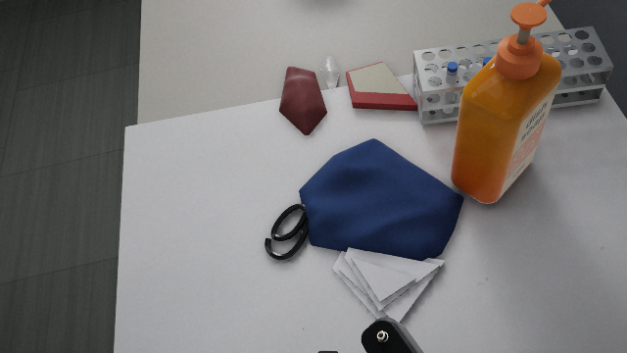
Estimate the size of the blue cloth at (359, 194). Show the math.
Real span ≈ 23.1 cm
Edges: (300, 187), (461, 208)
Apparent span = √((461 − 300)² + (208 − 187)²) = 162 px
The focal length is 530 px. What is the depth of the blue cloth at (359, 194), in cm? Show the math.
Depth = focal length × real span ÷ apparent span = 530 × 23.1 ÷ 162 = 75.6 cm
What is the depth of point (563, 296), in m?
0.664
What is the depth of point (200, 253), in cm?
76.8
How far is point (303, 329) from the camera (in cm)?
68.5
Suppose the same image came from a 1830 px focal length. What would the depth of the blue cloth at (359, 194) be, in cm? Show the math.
Depth = focal length × real span ÷ apparent span = 1830 × 23.1 ÷ 162 = 260.9 cm
